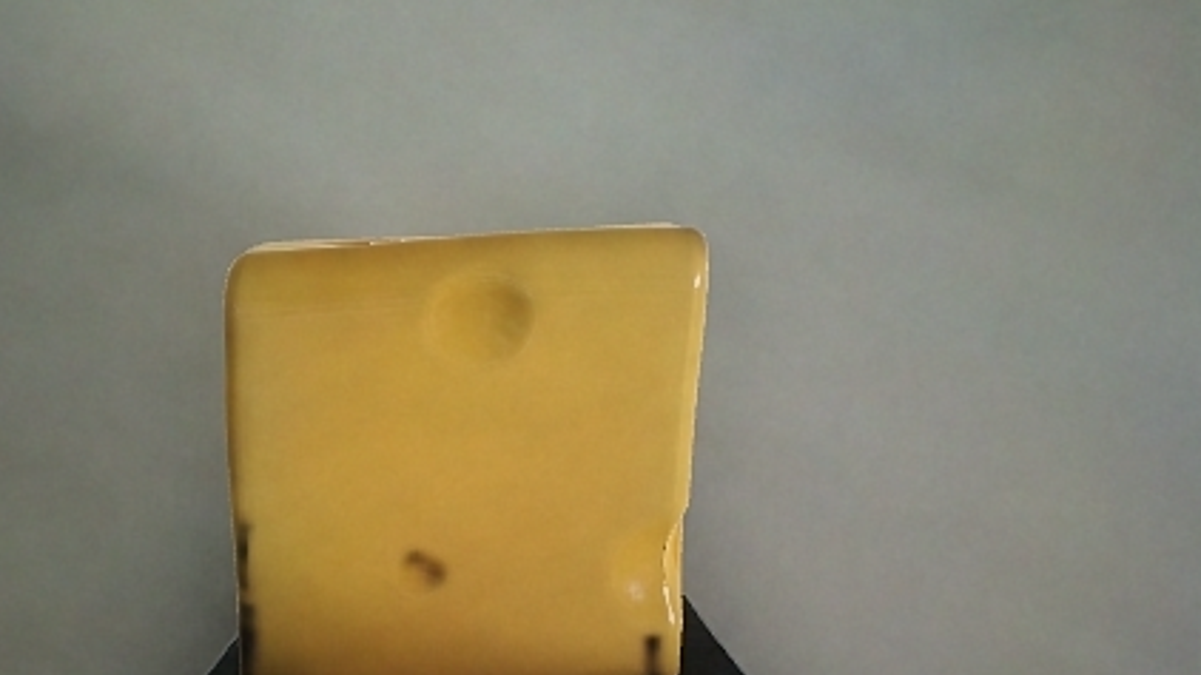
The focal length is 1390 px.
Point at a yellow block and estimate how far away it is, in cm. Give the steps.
Pixel: (402, 525)
Edge pixels: (234, 542), (680, 542)
Span in the image = 680 − 234 = 446 px
Real span ≈ 3.2 cm
Distance from the camera = focal length × real span / span in the image = 1390 × 3.2 / 446 = 10.0 cm
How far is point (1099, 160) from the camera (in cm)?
16.8
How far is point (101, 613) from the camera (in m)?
0.145
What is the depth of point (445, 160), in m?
0.164
